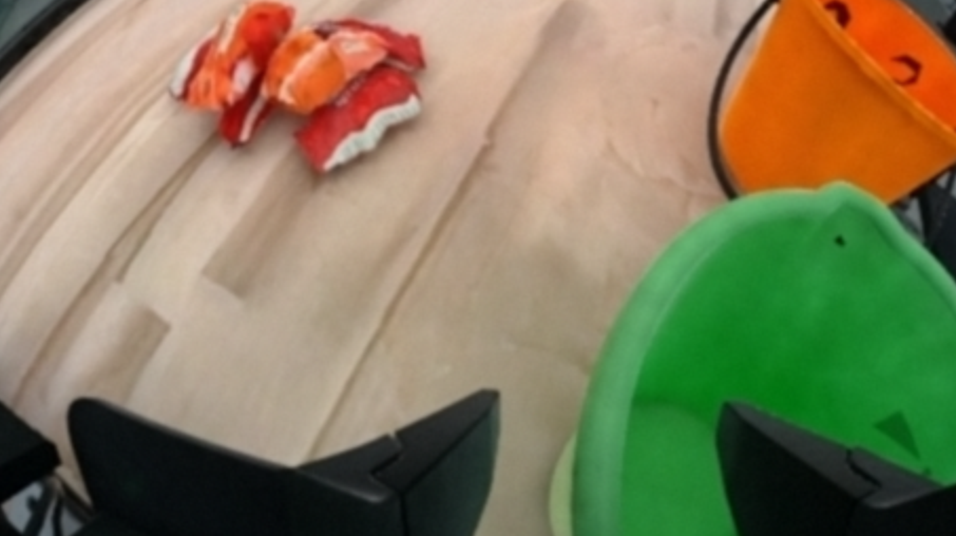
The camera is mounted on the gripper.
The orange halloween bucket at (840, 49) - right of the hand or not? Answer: yes
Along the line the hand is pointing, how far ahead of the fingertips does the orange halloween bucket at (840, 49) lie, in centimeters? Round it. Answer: 14 cm
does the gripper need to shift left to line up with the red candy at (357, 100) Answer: yes
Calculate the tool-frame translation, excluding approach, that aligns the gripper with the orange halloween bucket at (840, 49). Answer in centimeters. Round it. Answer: right: 13 cm / up: 12 cm
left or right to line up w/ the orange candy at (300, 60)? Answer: left
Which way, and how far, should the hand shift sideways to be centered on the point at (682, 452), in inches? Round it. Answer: right: 2 in
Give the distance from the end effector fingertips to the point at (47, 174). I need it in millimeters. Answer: 344 mm
